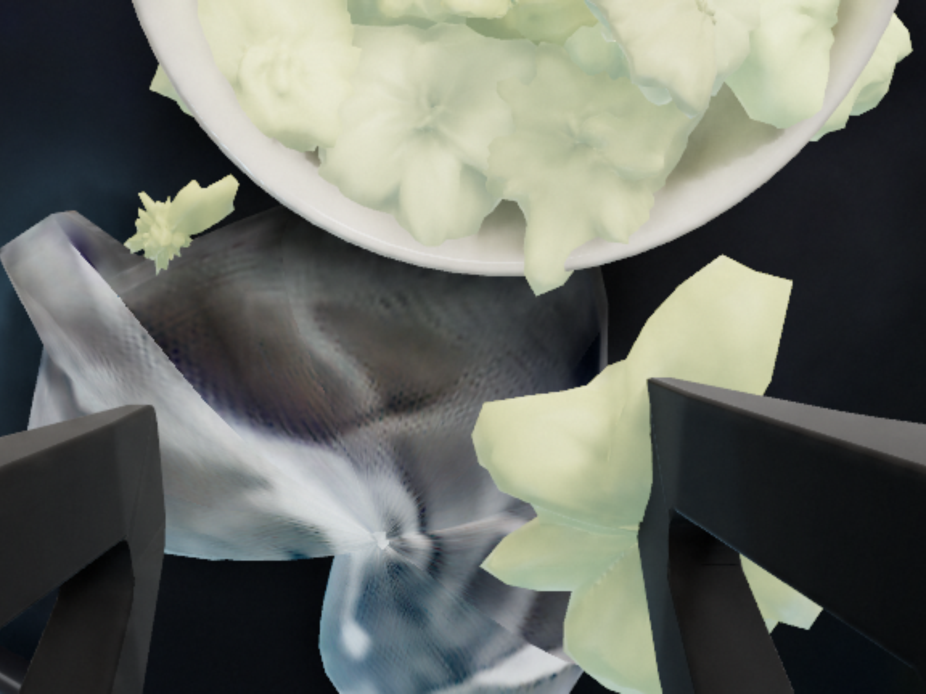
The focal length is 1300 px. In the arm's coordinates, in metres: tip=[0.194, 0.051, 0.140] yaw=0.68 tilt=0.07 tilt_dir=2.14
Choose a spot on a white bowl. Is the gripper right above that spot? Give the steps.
White bowl: at (325, 200)
Going straight down, the gripper lands at: (394, 178)
Offset right in the image ≈ -0.013 m
Offset up in the image ≈ -0.003 m
Image right, in the arm's axes = (cos(yaw), sin(yaw)) = (cos(0.68), sin(0.68)) = (0.778, 0.629)
Image up, in the arm's axes = (-sin(yaw), cos(yaw)) = (-0.629, 0.778)
Move = offset right × image right + offset up × image up = -0.013 × (0.778, 0.629) + (-0.003) × (-0.629, 0.778) = (-0.008, -0.011) m
New position = tip + move = (0.194, 0.051) + (-0.008, -0.011) = (0.186, 0.040) m
Length of the move = √((-0.008)² + (-0.011)²) = 0.014 m
Lined up (within 0.02 m)? 0.014 < 0.02, so yes
